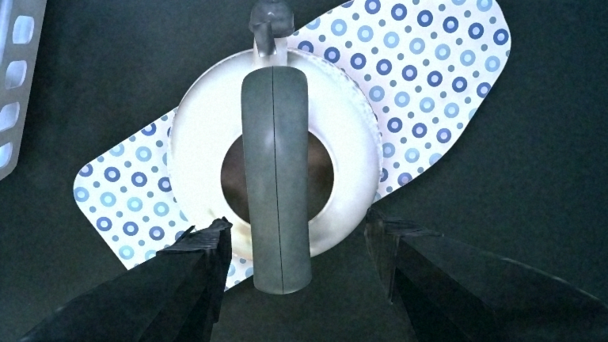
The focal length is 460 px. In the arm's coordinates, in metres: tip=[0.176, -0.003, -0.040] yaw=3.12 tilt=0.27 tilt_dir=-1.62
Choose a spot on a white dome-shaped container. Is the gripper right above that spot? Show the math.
White dome-shaped container: at (256, 123)
Going straight down, the gripper lands at: (295, 209)
Error right in the picture ≈ -0.013 m
Error up in the picture ≈ 0.031 m
Picture right, in the arm's axes = (cos(yaw), sin(yaw)) = (cos(3.12), sin(3.12)) = (-1.000, 0.022)
Picture up, in the arm's axes = (-sin(yaw), cos(yaw)) = (-0.022, -1.000)
Move = error right × picture right + error up × picture up = -0.013 × (-1.000, 0.022) + 0.031 × (-0.022, -1.000) = (0.012, -0.031) m
New position = tip + move = (0.176, -0.003) + (0.012, -0.031) = (0.188, -0.034) m
Length of the move = √(0.012² + (-0.031)²) = 0.033 m
Lined up (within 0.02 m)? 0.033 ≥ 0.02, so no
